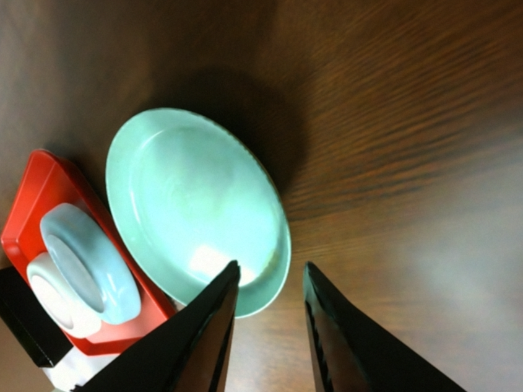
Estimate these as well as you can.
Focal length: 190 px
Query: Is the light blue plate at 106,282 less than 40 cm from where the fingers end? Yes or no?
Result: Yes
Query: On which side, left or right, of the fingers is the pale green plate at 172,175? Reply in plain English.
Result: Should be left.
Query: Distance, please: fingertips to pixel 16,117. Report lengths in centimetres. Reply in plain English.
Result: Approximately 39.7 cm.
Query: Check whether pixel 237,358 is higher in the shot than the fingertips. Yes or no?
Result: No.
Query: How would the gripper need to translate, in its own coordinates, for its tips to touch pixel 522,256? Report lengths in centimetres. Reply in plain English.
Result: Move 13.2 cm to the right, 0.3 cm up and 1.0 cm forward.
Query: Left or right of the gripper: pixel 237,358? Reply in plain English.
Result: That's left.
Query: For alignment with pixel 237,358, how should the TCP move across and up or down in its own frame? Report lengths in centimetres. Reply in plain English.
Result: The alignment correction needed for pixel 237,358 in the end effector's frame is 4.2 cm to the left and 20.2 cm down.
